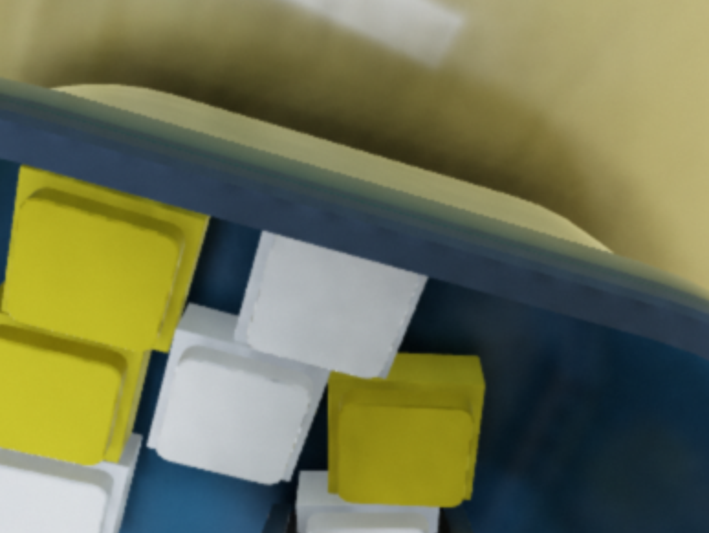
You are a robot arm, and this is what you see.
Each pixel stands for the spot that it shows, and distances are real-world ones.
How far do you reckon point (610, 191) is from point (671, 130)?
0.6 inches
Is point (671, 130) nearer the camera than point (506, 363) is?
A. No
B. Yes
B. Yes
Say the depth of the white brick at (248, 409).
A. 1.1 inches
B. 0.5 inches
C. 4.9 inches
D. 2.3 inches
C. 4.9 inches
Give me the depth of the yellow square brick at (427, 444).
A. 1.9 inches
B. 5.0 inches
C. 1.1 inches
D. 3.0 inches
B. 5.0 inches
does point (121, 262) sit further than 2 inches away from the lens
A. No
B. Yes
B. Yes
